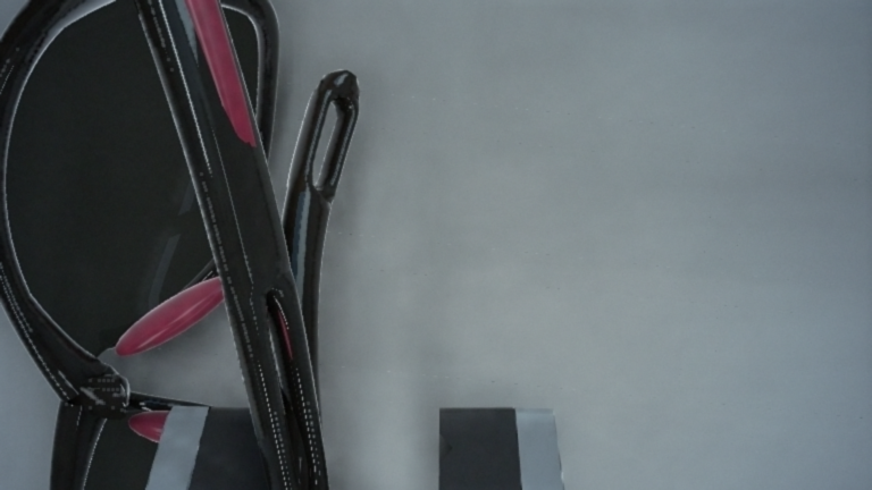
Is the spot at pixel (627,84) leftward or rightward of the gripper?
Answer:
right
Measure the sideways offset of the spot at pixel (341,72) from the jaws. Use inches. Use signs: + is left.
Answer:
+0.1
Estimate how far from the lens the spot at pixel (627,84) is. Use inches.
Answer:
5.9
Where does the spot at pixel (777,337) sit, left or right, with respect to the gripper?
Answer:
right
